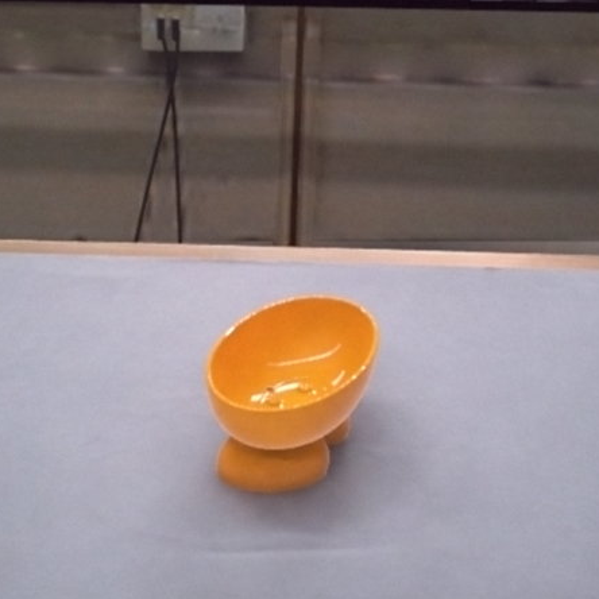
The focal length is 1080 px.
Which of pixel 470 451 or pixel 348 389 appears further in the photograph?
pixel 470 451

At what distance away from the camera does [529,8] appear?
1.286m

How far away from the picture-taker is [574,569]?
476mm

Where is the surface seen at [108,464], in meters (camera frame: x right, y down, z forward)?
(-0.094, 0.081, 0.533)

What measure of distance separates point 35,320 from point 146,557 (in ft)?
0.821

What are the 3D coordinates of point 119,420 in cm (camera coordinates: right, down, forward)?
(-9.5, 6.4, 57.2)

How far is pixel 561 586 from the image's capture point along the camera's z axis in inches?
18.34

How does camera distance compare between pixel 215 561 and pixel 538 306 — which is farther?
pixel 538 306

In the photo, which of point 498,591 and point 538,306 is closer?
point 498,591

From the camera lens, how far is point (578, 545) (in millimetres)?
491

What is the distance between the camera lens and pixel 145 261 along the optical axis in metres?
0.773

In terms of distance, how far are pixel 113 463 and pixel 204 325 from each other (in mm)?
162

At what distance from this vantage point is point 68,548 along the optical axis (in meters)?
0.473

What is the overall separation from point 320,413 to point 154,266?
0.306 metres

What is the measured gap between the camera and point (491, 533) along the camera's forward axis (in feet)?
1.629

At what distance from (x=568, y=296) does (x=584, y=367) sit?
0.105m

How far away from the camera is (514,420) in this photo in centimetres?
58.9
